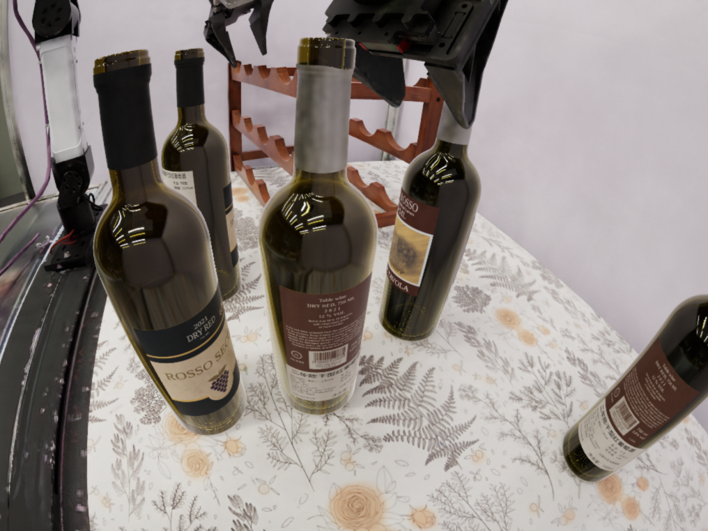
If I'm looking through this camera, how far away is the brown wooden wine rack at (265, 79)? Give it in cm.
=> 45.8 centimetres
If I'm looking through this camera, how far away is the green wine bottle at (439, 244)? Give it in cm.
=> 29.0 centimetres
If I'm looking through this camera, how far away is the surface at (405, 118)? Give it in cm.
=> 88.1 centimetres
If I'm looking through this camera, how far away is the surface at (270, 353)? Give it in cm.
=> 34.3 centimetres
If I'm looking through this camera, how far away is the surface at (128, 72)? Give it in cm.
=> 10.7 centimetres
